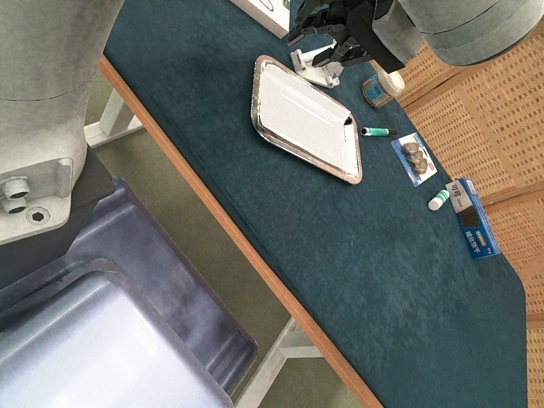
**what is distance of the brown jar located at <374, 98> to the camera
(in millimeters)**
778 mm.

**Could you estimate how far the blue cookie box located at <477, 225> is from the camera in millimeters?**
837 mm.

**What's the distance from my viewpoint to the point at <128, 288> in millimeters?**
291 mm.

